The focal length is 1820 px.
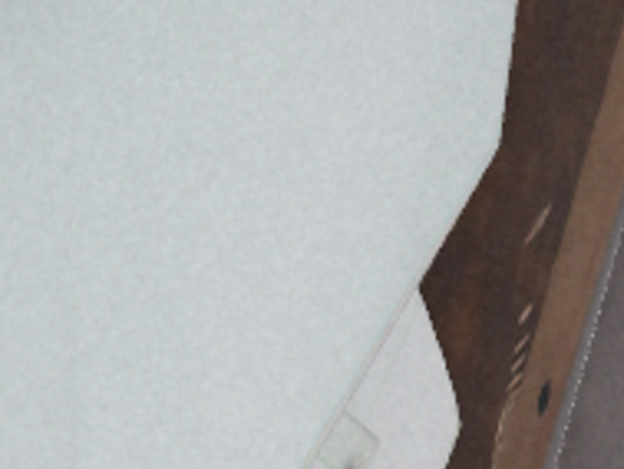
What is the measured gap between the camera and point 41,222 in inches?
5.47

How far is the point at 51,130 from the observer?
0.138 metres

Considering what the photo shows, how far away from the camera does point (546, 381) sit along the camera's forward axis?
17.18 inches

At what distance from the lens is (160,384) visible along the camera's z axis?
0.562 ft

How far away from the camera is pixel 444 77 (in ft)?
0.918

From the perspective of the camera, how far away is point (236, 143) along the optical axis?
184mm

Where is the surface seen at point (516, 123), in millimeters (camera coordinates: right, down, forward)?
(41, -22, 371)

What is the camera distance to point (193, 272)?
0.176m

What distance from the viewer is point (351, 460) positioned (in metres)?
0.274

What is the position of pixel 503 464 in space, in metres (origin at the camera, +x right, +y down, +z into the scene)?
(0.043, 0.052, 0.417)

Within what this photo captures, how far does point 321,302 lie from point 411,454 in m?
0.100

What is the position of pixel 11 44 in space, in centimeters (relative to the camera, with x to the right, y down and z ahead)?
(-2.1, -1.4, 13.0)

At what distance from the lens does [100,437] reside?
6.22 inches
